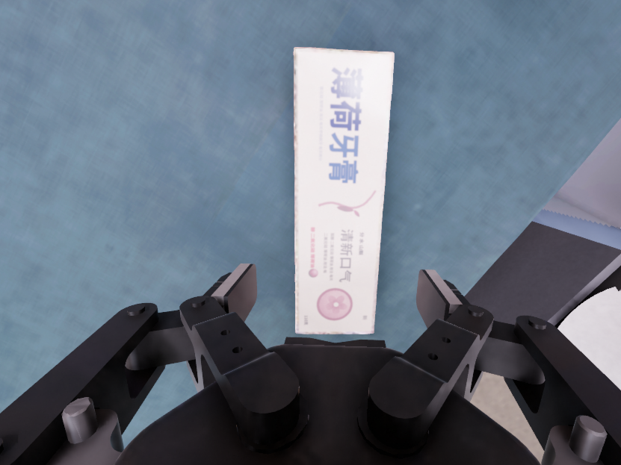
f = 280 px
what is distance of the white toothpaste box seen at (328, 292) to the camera 20.4 centimeters
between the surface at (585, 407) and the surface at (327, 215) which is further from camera the surface at (327, 215)
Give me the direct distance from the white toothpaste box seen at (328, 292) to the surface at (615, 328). 23.8 centimeters
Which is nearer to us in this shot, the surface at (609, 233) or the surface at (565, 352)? the surface at (565, 352)
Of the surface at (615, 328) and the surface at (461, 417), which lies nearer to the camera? the surface at (461, 417)
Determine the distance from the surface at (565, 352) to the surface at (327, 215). 13.7 centimeters
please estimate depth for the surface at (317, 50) 16.0 centimeters
